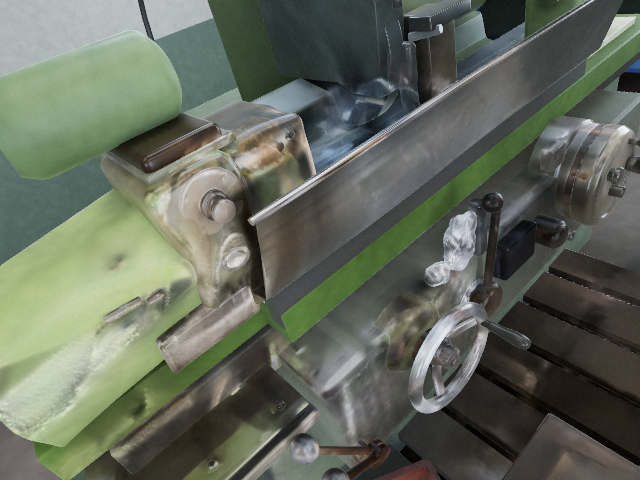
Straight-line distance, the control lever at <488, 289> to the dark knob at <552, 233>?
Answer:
8.5 inches.
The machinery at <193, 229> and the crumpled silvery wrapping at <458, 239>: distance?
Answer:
18.3 inches.
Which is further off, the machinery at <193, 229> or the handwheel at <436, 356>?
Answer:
The handwheel.
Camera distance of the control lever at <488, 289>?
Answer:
32.8 inches.
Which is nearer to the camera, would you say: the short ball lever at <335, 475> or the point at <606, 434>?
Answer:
The short ball lever at <335, 475>.
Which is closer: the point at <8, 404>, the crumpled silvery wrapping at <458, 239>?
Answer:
The point at <8, 404>.
